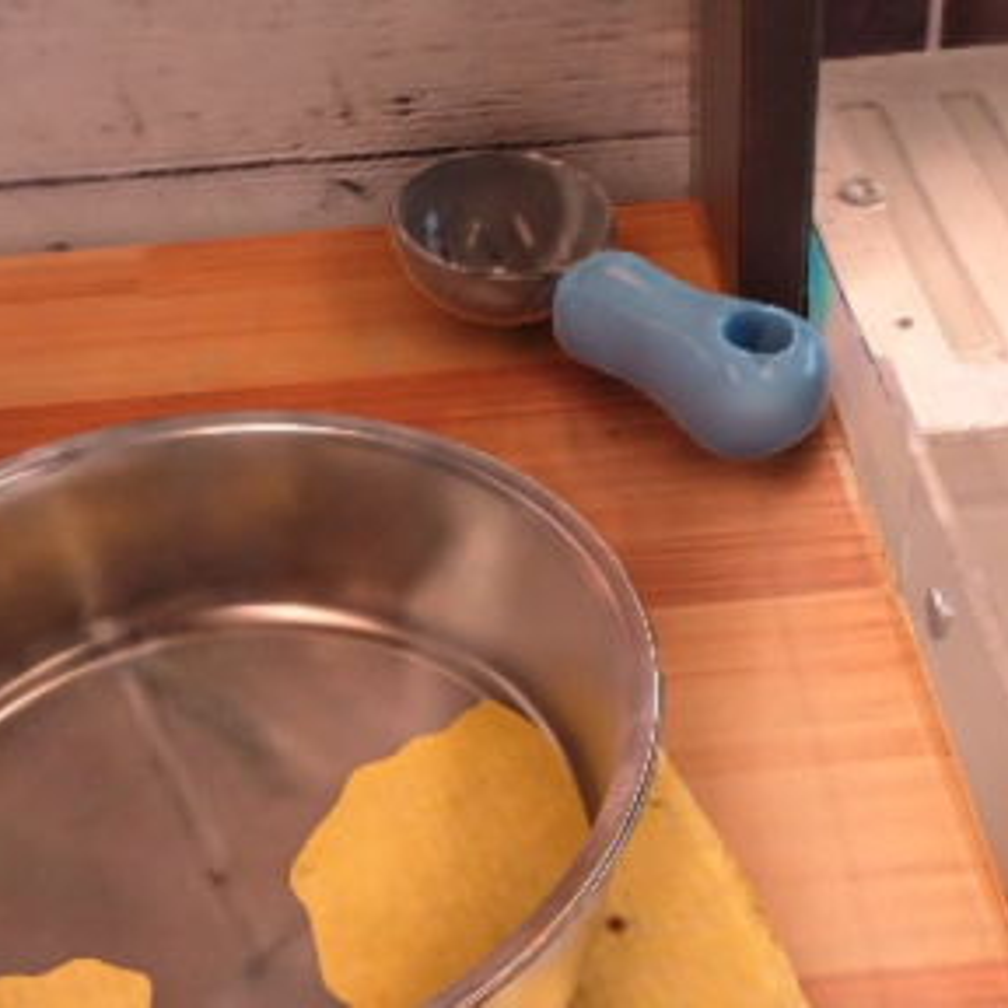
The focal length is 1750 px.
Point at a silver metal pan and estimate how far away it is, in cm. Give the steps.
Pixel: (169, 600)
Edge pixels: (145, 420), (145, 976)
Size in pixels = 976 - 420 = 556 px
True size ≈ 6.6 cm
Depth = focal length · true size / size in pixels = 1750 · 6.6 / 556 = 20.8 cm
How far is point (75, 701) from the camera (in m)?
0.21
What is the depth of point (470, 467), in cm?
20.2
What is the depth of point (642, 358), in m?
0.26
